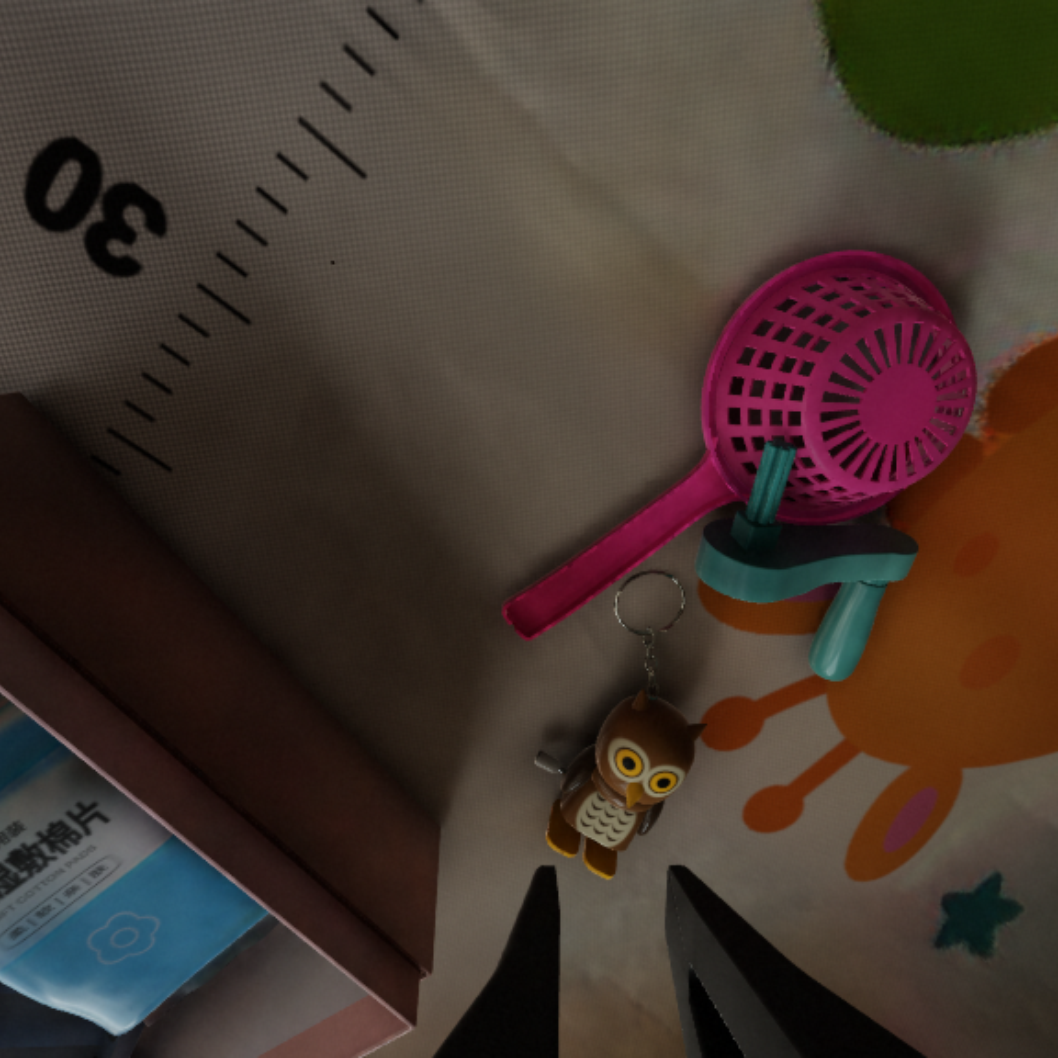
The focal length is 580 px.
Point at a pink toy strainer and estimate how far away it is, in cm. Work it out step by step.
Location: (908, 399)
Endpoints: (502, 613), (949, 307)
Apparent size = √((949 − 502)² + (613 − 307)²) = 542 px
True size ≈ 15.2 cm
Depth = focal length × true size ÷ apparent size = 580 × 15.2 ÷ 542 = 16.3 cm
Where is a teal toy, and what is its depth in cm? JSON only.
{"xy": [741, 559], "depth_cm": 16.4}
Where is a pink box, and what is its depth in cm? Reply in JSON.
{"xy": [79, 592], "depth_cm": 14.2}
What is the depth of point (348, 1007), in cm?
17.9
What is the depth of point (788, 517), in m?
0.192
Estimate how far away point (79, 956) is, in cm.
16.4
